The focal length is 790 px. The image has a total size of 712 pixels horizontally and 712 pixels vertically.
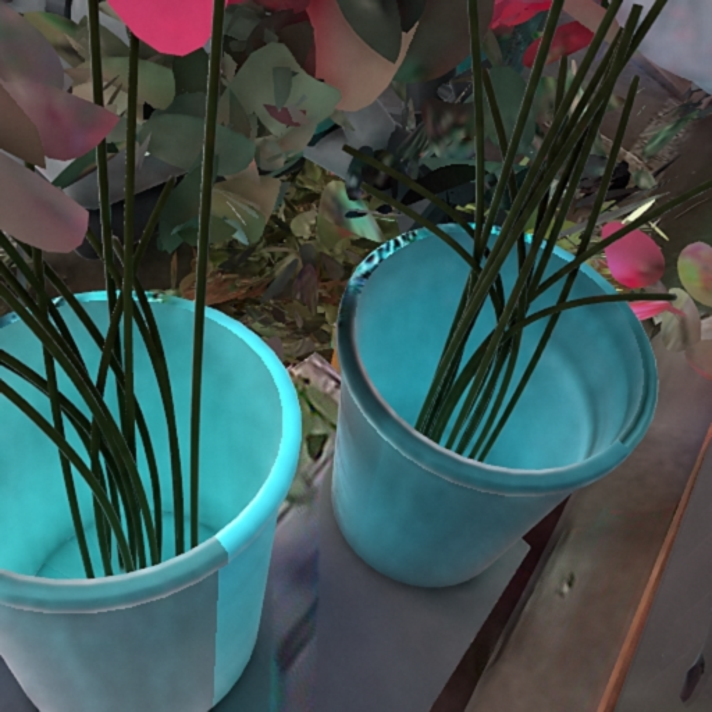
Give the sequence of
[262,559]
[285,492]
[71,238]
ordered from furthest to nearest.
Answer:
[262,559] > [285,492] > [71,238]

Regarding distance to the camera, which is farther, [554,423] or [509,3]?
[554,423]

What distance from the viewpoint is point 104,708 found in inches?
17.97

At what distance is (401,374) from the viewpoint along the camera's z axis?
628mm

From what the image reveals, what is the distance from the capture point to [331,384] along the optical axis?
712 millimetres

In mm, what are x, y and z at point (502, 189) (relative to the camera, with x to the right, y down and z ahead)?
(78, -89, 423)

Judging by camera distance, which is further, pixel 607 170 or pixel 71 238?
pixel 607 170

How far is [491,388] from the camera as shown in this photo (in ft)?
1.677

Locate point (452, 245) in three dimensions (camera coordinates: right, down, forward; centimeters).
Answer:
(5.6, -6.5, 46.3)

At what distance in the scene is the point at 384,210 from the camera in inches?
19.46

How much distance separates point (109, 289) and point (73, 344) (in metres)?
0.035

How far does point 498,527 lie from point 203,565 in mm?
204

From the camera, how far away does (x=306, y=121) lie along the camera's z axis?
0.478 m

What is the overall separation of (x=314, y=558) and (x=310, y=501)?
0.049 meters

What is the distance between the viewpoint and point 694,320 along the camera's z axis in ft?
3.160

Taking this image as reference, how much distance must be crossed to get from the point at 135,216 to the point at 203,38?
2.234ft

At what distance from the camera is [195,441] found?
1.410 ft

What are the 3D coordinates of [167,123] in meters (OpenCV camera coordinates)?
(-0.105, -0.129, 0.441)

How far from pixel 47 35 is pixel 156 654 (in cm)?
33.3

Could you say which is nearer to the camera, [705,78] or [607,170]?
[705,78]

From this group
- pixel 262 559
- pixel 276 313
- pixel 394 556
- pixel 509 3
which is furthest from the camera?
pixel 276 313

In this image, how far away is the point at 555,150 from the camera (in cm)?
44.8

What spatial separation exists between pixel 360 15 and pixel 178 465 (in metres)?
0.269
